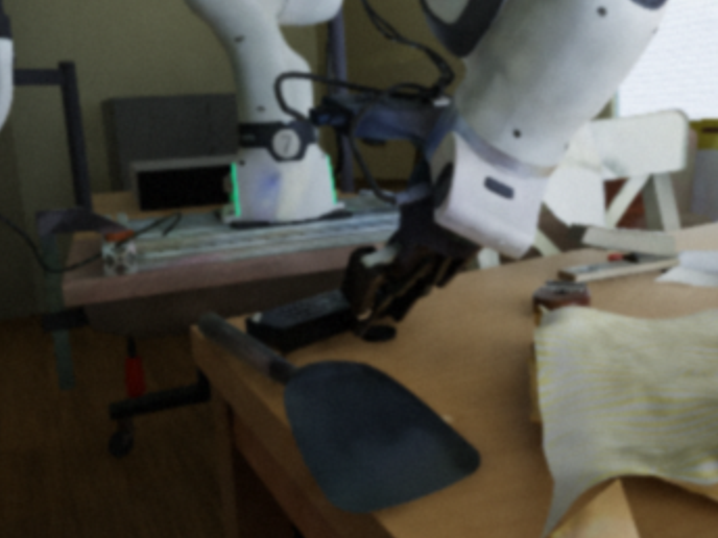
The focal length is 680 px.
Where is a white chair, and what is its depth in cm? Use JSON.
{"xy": [650, 165], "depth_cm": 103.7}
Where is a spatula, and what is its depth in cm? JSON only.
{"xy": [343, 436], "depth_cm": 37.7}
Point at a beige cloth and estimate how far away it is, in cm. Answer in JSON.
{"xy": [650, 413], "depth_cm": 35.2}
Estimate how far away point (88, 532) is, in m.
1.600
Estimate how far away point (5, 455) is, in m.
2.012
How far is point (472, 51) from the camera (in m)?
0.447
